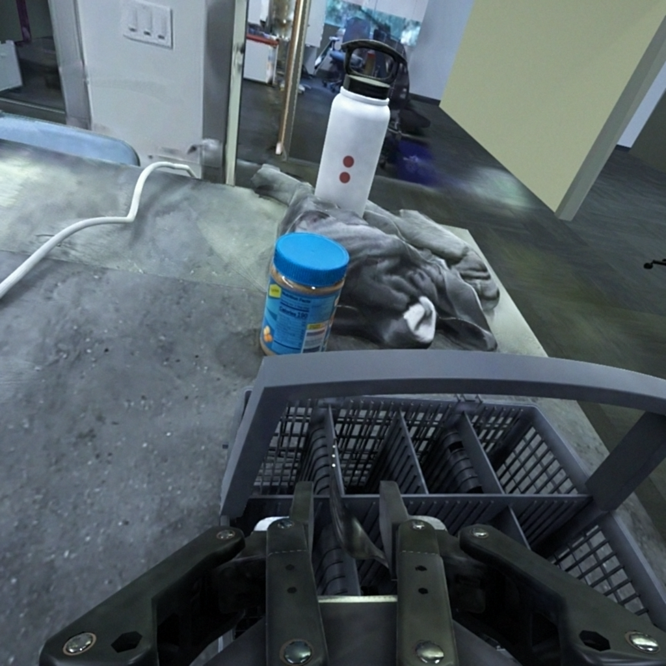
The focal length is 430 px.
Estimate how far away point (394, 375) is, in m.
0.160
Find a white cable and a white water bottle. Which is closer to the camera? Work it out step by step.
White cable: at (9, 280), depth: about 45.5 cm
White water bottle: at (350, 166), depth: about 67.0 cm
Compare the depths: 45.5 < 67.0
Closer to the camera: white cable
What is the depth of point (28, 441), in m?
0.336
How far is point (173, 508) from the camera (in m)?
0.319
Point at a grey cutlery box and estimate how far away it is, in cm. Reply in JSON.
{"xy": [469, 469], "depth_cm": 28.8}
